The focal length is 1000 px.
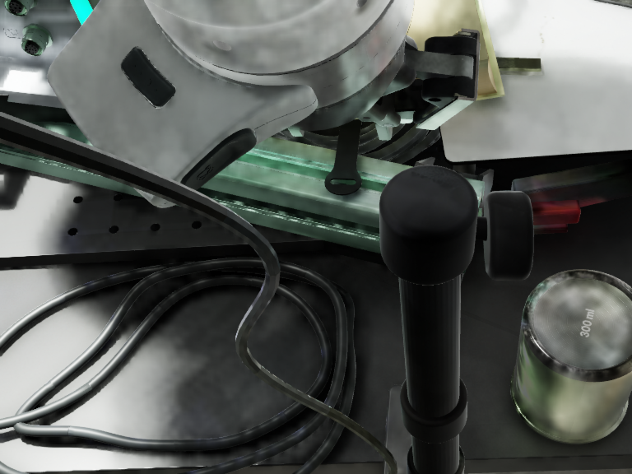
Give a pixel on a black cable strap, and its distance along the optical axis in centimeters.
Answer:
(341, 167), 57.4 centimeters

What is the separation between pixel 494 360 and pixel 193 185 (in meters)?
0.263

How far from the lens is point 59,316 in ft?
1.930

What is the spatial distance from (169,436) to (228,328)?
0.237 ft

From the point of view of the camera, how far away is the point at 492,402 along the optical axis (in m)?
0.535

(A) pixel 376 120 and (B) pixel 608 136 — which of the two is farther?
(B) pixel 608 136

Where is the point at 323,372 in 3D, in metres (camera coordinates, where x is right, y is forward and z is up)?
(0.004, 0.546, -0.074)

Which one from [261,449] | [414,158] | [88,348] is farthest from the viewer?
[414,158]

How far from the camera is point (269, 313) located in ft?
1.902

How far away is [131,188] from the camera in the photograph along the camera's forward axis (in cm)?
62.1

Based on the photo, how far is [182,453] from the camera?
530mm

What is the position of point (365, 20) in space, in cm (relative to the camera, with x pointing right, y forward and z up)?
(1.5, 30.2, 6.5)

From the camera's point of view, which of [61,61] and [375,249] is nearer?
[61,61]

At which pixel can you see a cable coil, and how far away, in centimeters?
(276, 420), 53.1 centimeters

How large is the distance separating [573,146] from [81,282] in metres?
0.299

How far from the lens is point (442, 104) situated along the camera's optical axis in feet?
1.461

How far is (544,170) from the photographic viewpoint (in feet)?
2.068

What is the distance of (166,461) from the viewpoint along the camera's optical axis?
1.731 ft

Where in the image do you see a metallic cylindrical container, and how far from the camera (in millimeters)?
[583,308], 487 millimeters

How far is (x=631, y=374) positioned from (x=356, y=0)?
26.1 cm
